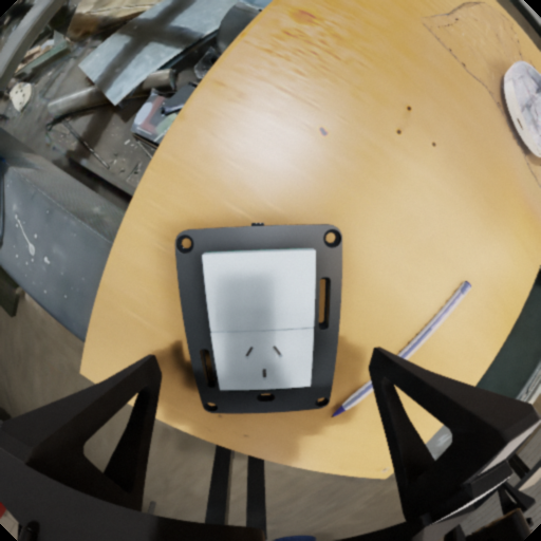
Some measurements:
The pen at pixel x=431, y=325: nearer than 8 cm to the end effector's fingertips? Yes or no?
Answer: no
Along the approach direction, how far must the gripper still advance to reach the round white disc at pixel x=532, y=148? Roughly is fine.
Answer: 6 cm
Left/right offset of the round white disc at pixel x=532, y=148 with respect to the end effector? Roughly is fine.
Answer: 23 cm right
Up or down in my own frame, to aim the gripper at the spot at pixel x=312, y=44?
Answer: up
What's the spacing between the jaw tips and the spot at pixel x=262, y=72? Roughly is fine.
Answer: 16 cm
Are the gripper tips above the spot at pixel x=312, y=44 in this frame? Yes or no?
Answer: no
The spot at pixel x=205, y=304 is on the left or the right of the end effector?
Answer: left
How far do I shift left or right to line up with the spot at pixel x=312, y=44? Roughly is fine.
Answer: 3 cm right
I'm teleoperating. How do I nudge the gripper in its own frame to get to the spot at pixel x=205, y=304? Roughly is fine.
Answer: 3 cm left, then 2 cm up, then 2 cm forward
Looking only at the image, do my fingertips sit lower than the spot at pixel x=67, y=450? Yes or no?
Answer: no
